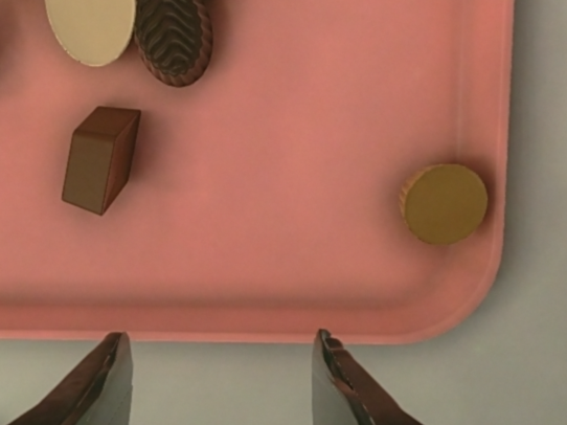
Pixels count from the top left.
I need the width of the round brown chocolate at <452, 201>. Answer in centimeters. 2.7 cm.
How far does the dark chocolate at <173, 23> sit from the round brown chocolate at <452, 201> in centimeters? 10.4 cm.
